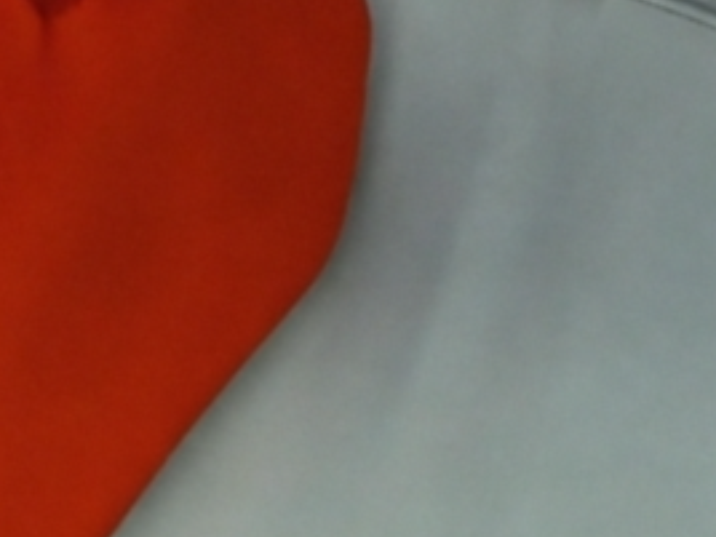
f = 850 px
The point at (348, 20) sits 25.2 cm from the camera.
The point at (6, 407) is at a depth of 21.3 cm.
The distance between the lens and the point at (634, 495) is 22.6 cm.
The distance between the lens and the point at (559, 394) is 23.9 cm.
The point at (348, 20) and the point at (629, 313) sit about 12.2 cm from each other.
